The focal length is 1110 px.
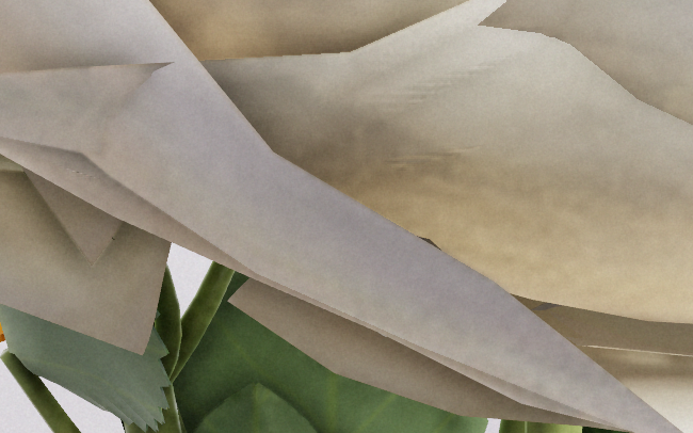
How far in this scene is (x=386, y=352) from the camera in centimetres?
5.0

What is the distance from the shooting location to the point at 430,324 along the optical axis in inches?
1.26

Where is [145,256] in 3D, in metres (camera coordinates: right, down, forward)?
(-0.009, 0.002, 0.050)

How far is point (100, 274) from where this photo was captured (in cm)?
4.8

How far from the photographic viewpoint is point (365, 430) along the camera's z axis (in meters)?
0.09

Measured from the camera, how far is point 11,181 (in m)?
0.05

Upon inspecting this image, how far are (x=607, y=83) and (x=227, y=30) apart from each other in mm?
11

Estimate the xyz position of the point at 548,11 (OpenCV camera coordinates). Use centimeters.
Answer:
(0.6, -0.6, 3.1)

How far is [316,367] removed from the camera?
3.63 inches

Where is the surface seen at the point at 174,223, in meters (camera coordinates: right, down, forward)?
(-0.006, 0.000, 0.041)

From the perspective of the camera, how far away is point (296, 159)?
3.3 centimetres

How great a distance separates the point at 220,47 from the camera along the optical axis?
3.3 centimetres

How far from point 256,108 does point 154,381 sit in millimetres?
31

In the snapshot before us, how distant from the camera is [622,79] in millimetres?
32
